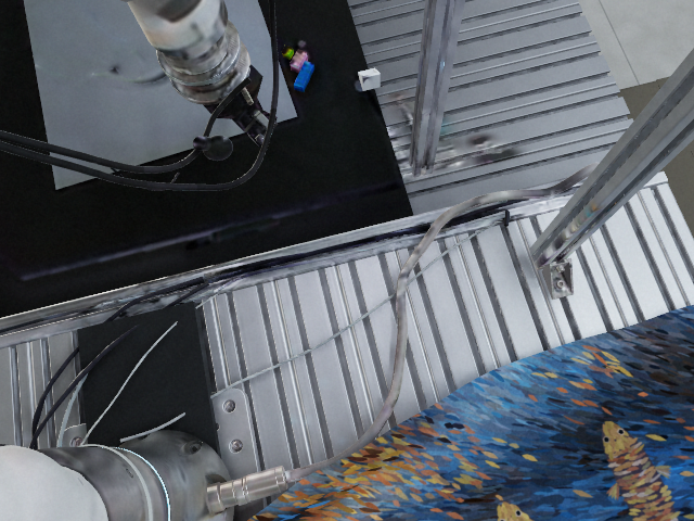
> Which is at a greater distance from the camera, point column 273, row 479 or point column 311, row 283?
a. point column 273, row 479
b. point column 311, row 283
b. point column 311, row 283
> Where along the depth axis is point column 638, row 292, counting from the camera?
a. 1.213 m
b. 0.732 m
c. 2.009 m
b. 0.732 m
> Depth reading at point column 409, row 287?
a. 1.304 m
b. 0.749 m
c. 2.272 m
b. 0.749 m
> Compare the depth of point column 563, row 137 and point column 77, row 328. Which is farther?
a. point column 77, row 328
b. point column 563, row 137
b. point column 563, row 137
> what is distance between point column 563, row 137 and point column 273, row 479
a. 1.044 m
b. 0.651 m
b. 0.651 m
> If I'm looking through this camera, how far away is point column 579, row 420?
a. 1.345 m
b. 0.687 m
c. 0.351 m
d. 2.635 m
b. 0.687 m
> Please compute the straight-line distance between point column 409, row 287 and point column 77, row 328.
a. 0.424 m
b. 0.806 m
a. 0.424 m
